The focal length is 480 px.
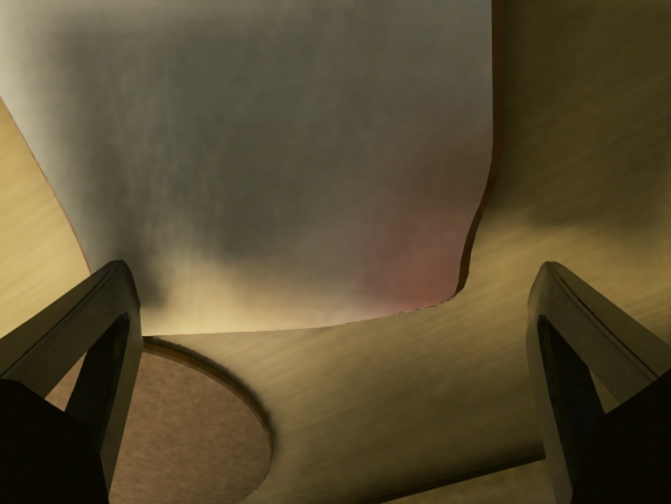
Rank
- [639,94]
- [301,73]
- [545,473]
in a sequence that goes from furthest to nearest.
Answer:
[545,473] > [639,94] > [301,73]

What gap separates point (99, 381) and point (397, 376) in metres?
0.09

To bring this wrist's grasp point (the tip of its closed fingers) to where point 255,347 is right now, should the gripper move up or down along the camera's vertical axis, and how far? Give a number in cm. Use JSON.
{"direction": "down", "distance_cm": 2.3}

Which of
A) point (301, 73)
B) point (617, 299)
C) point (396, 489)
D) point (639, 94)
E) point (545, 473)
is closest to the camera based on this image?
point (301, 73)

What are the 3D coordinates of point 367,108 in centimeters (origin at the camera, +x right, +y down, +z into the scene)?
(0.6, -2.7, 9.2)

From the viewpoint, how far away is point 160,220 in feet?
0.35

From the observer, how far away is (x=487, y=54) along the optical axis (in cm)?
8.6

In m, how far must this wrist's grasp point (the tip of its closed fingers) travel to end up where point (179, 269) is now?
0.04

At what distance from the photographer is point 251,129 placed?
9.5 centimetres

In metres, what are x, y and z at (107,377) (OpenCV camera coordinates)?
(-0.050, 0.027, 0.105)

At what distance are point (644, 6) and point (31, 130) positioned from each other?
12.8 cm

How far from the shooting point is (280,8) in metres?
0.08

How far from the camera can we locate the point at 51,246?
13.5 cm

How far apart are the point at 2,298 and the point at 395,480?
155 mm

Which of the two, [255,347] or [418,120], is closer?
[418,120]

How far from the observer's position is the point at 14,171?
12.3 centimetres

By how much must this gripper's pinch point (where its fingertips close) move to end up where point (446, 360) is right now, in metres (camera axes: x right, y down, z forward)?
(0.037, 0.028, 0.043)

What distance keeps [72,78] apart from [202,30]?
0.03m

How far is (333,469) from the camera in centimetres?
19.0

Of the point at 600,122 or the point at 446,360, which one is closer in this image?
the point at 600,122

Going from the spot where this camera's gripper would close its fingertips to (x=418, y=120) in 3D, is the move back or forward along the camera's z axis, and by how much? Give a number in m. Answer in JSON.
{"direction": "back", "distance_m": 0.021}

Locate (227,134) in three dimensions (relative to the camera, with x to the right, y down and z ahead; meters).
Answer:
(-0.021, -0.023, 0.096)

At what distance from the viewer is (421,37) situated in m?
0.09

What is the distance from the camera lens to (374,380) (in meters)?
0.16

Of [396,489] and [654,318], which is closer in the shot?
[654,318]

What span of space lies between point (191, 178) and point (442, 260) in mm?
58

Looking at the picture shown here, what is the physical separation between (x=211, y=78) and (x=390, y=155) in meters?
0.04
